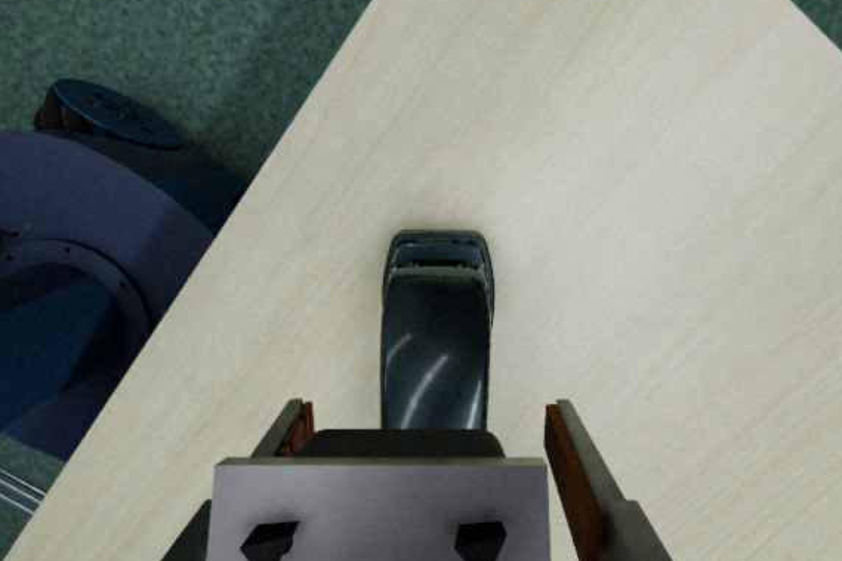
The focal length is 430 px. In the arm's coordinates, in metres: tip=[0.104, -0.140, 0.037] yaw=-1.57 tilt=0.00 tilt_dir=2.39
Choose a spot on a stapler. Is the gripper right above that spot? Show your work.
Stapler: at (426, 281)
Spot straight below the gripper: (433, 369)
Gap right in the picture ~ -0.003 m
Gap up in the picture ~ 0.025 m
Picture right, in the arm's axes = (cos(yaw), sin(yaw)) = (cos(-1.57), sin(-1.57)) = (0.001, -1.000)
Picture up, in the arm's axes = (-sin(yaw), cos(yaw)) = (1.000, 0.001)
Move = gap right * picture right + gap up * picture up = -0.003 * (0.001, -1.000) + 0.025 * (1.000, 0.001) = (0.025, 0.003) m
New position = tip + move = (0.104, -0.140) + (0.025, 0.003) = (0.129, -0.137) m
Distance to move = sqrt(0.025**2 + 0.003**2) = 0.025 m
Lined up (within 0.02 m)? 0.025 >= 0.02, so no
